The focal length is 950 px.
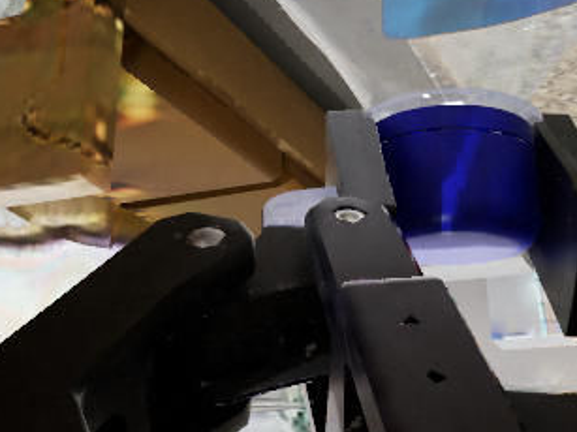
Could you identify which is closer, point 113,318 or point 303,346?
point 113,318

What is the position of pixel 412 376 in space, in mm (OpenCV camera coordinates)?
(11, 15, 88)

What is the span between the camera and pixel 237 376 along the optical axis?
4.83 inches

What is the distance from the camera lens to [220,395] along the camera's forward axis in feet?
0.41

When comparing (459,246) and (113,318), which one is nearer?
(113,318)

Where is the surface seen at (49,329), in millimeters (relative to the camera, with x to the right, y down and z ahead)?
(-25, 12, 101)

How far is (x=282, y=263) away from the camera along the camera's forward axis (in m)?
0.12

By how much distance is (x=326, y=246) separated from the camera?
4.56 inches

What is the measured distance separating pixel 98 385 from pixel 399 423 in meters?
0.03

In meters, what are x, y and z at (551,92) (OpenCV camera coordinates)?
(0.171, -0.080, 0.610)

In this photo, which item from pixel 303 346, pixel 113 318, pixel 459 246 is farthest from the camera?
pixel 459 246

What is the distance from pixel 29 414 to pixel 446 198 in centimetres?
7.9

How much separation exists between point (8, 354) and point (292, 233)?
1.80 inches

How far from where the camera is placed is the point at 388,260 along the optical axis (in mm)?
114

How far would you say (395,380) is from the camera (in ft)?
0.29

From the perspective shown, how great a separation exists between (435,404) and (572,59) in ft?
1.69

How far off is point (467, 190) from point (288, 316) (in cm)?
4.2

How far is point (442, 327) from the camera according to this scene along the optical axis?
9.5 centimetres

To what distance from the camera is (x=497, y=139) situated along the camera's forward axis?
0.15m

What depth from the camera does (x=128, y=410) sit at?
103 millimetres

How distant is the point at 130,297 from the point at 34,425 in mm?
22

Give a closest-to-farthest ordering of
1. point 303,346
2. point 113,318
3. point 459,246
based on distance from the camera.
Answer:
point 113,318
point 303,346
point 459,246
